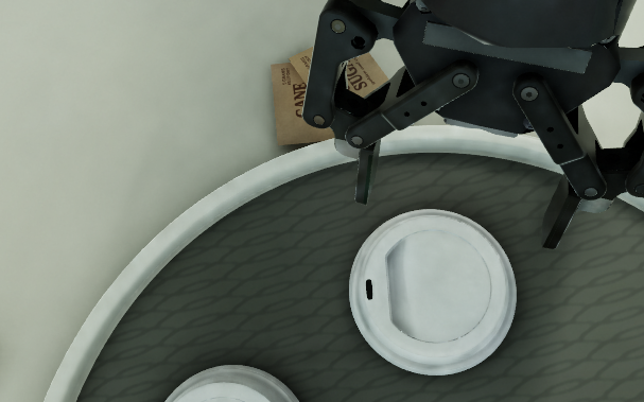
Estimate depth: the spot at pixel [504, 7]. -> 18.3 cm
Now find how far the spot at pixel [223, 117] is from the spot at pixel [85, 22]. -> 13.3 cm
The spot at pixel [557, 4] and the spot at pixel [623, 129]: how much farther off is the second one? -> 19.9 cm
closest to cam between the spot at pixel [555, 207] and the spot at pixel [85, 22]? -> The spot at pixel [555, 207]
